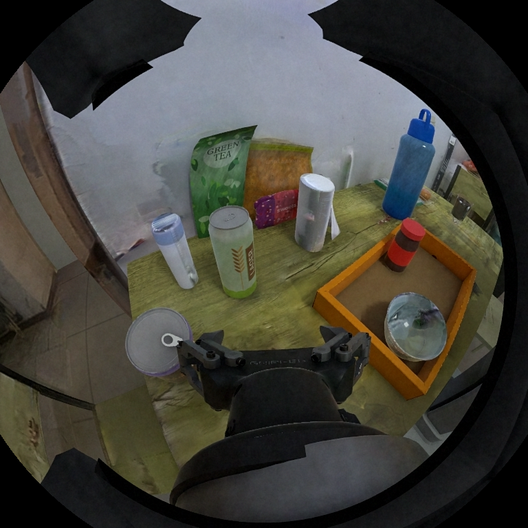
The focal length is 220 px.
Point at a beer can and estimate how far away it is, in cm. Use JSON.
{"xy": [223, 232], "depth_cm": 27.8}
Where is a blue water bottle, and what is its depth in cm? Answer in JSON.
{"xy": [408, 190], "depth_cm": 48.1}
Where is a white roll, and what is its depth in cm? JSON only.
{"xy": [311, 190], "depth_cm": 36.8}
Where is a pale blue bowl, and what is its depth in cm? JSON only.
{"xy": [410, 335], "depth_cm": 31.3}
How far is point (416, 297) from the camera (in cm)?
31.3
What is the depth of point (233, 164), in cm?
41.4
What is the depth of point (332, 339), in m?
0.13
